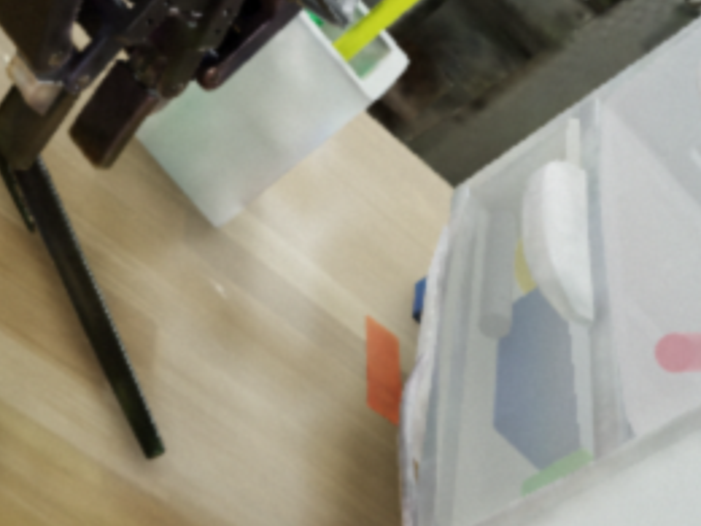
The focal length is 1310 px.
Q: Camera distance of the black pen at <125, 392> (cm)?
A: 45.5
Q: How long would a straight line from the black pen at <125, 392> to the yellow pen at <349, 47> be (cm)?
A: 17.7
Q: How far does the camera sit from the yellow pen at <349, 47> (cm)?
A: 54.1
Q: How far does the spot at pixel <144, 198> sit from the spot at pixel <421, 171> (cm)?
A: 27.4
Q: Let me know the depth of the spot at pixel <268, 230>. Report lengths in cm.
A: 61.0
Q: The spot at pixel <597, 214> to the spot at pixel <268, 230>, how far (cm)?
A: 15.8
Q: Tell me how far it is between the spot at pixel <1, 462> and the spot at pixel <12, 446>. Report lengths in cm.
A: 0.9
